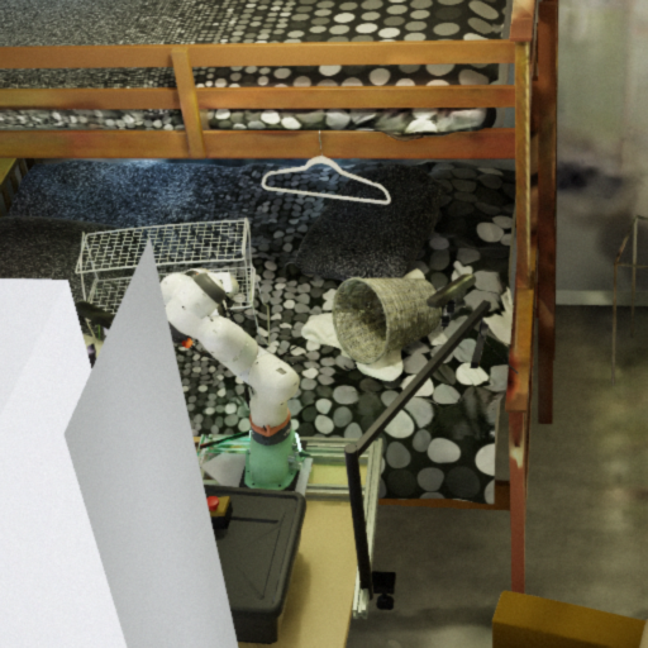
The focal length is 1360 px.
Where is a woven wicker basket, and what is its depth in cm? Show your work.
Location: (415, 324)
Edges: (333, 320), (440, 320)
Apparent size = 440 - 333 = 107 px
True size ~ 35.5 cm
Depth = focal length * true size / apparent size = 1360 * 35.5 / 107 = 451.2 cm
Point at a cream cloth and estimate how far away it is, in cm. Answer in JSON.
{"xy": [314, 328], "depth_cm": 460.1}
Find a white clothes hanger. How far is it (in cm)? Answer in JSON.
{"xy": [324, 160], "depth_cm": 427.8}
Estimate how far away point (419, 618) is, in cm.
459.4
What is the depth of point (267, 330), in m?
4.70
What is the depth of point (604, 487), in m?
4.98
